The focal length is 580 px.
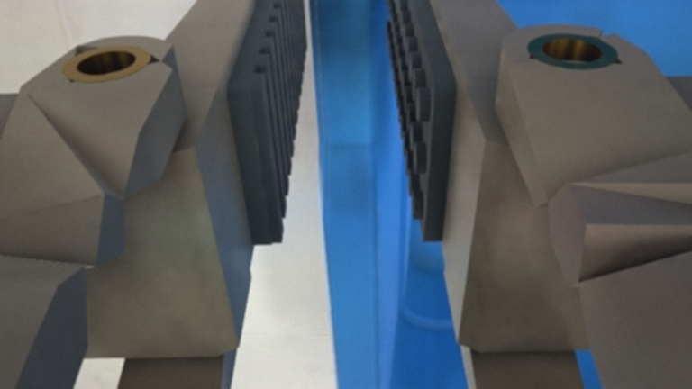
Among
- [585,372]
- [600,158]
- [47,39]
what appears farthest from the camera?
[585,372]

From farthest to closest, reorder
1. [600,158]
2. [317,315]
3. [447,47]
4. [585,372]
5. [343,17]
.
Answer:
[317,315], [585,372], [343,17], [447,47], [600,158]

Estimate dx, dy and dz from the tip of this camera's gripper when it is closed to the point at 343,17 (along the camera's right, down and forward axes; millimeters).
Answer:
(0, 2, 5)

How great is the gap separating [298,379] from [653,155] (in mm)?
271

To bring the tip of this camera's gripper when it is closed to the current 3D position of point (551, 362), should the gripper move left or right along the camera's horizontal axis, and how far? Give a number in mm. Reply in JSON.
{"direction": "right", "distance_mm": 19}

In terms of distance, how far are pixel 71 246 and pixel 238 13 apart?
0.136 feet

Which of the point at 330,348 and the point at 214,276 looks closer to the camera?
the point at 214,276

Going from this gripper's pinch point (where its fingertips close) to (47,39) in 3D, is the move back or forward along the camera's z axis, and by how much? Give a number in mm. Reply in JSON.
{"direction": "forward", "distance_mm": 80}

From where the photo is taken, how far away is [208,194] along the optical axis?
4.4 centimetres

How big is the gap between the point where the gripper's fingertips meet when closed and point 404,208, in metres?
0.094

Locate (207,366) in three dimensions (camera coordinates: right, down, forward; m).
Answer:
(-0.013, 0.016, 0.053)

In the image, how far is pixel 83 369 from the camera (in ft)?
0.911

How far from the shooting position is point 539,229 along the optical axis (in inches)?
1.71

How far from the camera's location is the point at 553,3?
6.61 inches

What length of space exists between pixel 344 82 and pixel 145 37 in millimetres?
68

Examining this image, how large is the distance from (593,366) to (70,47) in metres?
0.204

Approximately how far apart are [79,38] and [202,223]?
15.9cm

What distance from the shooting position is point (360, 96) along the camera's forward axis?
112mm

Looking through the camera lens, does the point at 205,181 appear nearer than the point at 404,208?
Yes

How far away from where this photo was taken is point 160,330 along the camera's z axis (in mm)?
51

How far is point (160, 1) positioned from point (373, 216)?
0.330 feet

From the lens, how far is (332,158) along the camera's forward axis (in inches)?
4.68

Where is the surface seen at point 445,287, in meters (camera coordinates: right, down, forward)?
(0.039, 0.036, 0.224)

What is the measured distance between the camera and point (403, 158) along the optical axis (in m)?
0.169

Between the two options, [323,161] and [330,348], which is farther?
[330,348]

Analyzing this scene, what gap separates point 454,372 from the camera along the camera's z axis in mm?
202

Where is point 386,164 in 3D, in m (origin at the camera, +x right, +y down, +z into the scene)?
(0.009, -0.007, 0.129)
